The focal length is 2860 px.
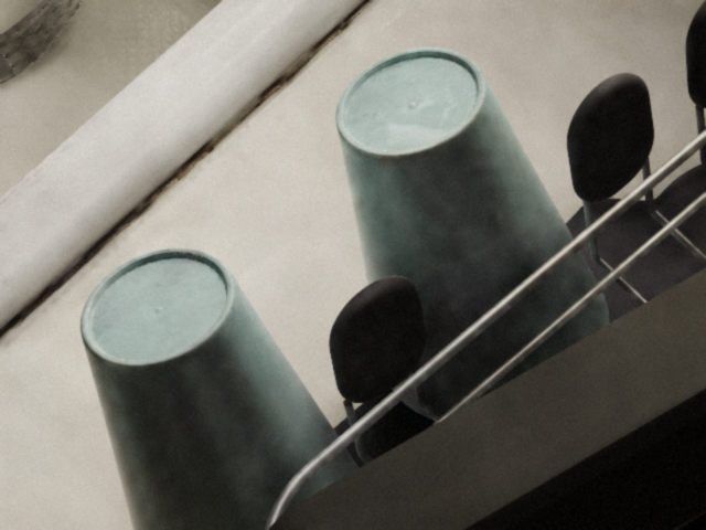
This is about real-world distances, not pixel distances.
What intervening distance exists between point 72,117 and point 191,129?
257 mm

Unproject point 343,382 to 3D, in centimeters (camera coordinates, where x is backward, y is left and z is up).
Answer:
(-101.3, 0.3, -4.2)

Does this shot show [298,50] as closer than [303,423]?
No

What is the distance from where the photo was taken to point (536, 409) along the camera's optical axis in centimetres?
55.2

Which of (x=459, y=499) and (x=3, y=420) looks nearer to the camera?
(x=459, y=499)

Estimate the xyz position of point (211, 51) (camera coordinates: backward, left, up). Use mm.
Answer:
(-1193, 59, 89)

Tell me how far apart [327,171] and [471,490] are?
0.647 metres

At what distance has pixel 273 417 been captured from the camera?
982 millimetres

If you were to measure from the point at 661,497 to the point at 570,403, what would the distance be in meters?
0.025

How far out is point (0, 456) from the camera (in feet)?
3.686

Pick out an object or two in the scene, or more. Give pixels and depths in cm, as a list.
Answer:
- dish rack [614, 147]: 105.0 cm

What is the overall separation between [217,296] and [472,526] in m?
0.438

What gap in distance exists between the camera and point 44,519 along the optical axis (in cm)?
110.9

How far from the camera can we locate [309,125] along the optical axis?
1195 mm

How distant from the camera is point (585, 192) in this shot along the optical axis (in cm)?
105.6

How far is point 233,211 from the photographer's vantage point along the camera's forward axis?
117.5cm

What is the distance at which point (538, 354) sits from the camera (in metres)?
1.048
